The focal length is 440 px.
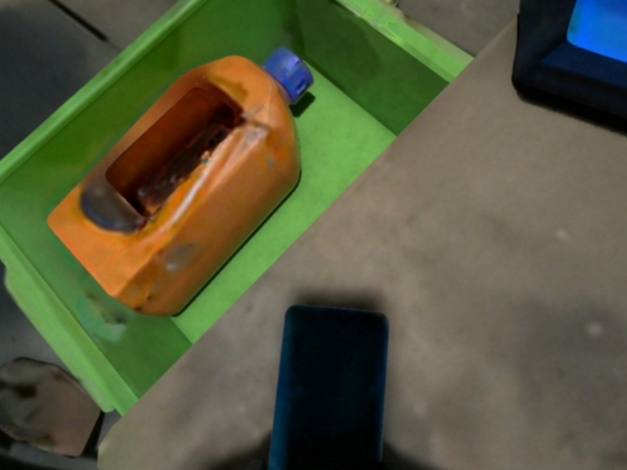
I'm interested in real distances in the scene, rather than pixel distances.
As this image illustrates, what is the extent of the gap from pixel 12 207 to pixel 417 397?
0.319m

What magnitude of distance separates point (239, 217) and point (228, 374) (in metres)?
0.188

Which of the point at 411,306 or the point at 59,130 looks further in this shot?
the point at 59,130

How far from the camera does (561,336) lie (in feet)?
0.394

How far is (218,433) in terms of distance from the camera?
131mm

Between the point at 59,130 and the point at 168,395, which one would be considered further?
the point at 59,130

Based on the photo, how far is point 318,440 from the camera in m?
0.097

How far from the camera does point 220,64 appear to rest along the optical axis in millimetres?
312

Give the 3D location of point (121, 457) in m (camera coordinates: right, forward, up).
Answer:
(-0.058, 0.134, -0.068)

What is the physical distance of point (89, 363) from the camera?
0.859 ft

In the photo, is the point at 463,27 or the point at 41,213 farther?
the point at 463,27

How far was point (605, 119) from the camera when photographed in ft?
0.428

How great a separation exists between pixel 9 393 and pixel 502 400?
37.1 cm

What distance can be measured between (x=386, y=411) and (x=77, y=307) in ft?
0.773

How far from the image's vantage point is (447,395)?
0.122 metres

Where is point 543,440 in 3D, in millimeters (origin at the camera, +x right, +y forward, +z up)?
(60, 115, -54)

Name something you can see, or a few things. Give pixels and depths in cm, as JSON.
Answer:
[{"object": "orange cut-open plastic bottle", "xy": [198, 198], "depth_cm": 29.3}, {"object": "flat brownish scrap", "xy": [29, 399], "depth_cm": 33.9}, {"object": "blue lighter", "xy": [344, 384], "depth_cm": 9.8}]

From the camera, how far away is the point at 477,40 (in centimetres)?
37.1
